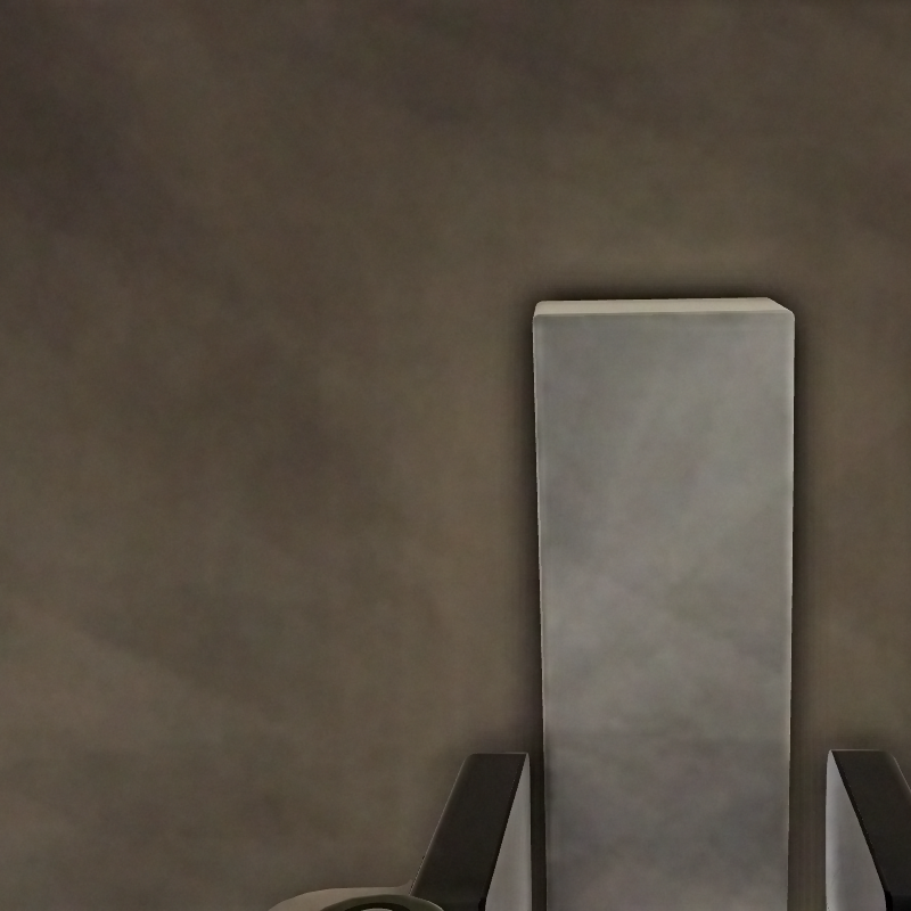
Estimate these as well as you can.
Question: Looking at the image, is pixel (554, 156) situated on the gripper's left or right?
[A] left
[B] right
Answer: [A]

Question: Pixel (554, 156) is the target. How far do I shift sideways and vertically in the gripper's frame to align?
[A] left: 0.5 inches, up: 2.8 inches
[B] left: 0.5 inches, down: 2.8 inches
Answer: [A]

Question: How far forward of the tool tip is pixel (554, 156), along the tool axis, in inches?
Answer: 0.4 inches

